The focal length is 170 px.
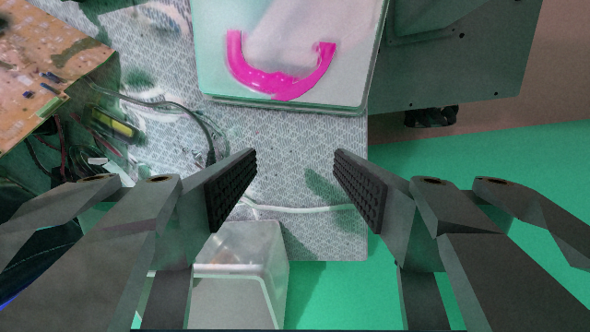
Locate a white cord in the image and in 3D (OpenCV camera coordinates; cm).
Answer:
[294, 210], at (-0.1, 5.8, 22.1)

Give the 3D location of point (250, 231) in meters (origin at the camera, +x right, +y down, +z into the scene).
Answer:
(-0.056, 0.082, 0.216)

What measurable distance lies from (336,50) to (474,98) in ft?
2.096

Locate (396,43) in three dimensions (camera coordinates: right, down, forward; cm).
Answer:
(29.2, -35.0, 49.0)

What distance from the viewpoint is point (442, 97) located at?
1.732 ft

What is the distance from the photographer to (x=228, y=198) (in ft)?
0.246

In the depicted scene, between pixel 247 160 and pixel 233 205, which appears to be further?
pixel 247 160

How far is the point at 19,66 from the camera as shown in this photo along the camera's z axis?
0.170 meters

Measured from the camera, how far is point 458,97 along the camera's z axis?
0.523 metres

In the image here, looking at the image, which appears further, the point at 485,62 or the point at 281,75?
the point at 485,62

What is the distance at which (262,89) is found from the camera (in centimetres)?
16.3

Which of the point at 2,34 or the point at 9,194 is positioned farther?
the point at 9,194

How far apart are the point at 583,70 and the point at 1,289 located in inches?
66.56

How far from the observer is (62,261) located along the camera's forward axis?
20mm

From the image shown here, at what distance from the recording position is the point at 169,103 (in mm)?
178

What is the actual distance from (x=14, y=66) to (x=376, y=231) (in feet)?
1.142

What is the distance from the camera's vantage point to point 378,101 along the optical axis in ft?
1.821

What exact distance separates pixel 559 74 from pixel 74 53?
1.455m
